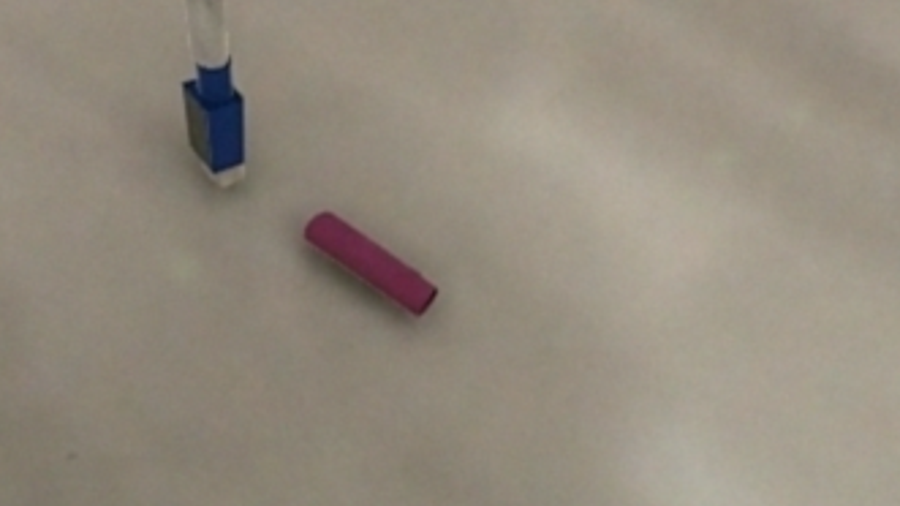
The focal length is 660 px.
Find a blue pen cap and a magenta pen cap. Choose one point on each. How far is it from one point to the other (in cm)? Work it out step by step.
Blue pen cap: at (221, 99), depth ≈ 17.9 cm
Magenta pen cap: at (365, 254), depth ≈ 19.2 cm
Offset in the image plane ≈ 5.4 cm
Depth offset = 19.2 − 17.9 = 1.3 cm
Total distance = √(offset in the image plane² + depth offset²) = √(5.4² + 1.3²) = 5.6 cm
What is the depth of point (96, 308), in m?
0.17
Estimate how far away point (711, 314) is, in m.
0.23
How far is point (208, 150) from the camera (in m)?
0.19
